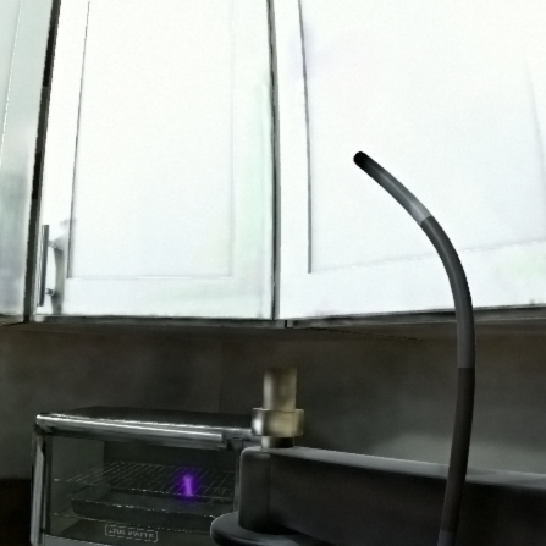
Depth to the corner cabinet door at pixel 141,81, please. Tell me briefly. 885 millimeters from the camera.
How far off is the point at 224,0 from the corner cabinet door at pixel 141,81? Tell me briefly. Just about 200 millimeters.
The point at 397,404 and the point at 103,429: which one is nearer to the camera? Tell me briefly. The point at 103,429.
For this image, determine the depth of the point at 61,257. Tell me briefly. Depth: 845 millimeters.
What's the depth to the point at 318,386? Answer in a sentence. It's roughly 1169 millimeters from the lens.
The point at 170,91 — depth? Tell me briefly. Depth: 874 millimeters.
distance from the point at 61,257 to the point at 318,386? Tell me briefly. 594 millimeters
